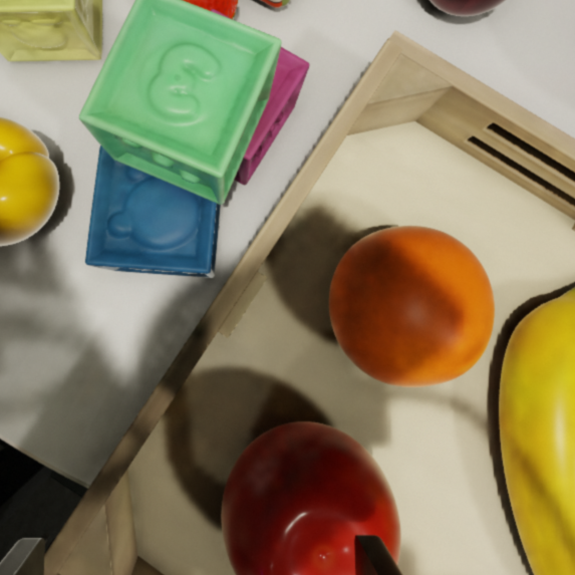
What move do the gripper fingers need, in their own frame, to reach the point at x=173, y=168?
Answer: 1.5 cm to the left, 12.7 cm up and 4.0 cm forward.
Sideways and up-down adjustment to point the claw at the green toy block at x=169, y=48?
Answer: Roughly 1.3 cm to the left and 16.2 cm up.
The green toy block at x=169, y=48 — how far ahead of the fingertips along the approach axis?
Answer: 0.7 cm along the approach axis.
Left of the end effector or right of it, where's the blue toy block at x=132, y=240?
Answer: Left, I think.
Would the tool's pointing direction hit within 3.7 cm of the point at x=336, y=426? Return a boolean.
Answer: false
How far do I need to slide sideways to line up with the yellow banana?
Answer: From here, 14.2 cm to the right.
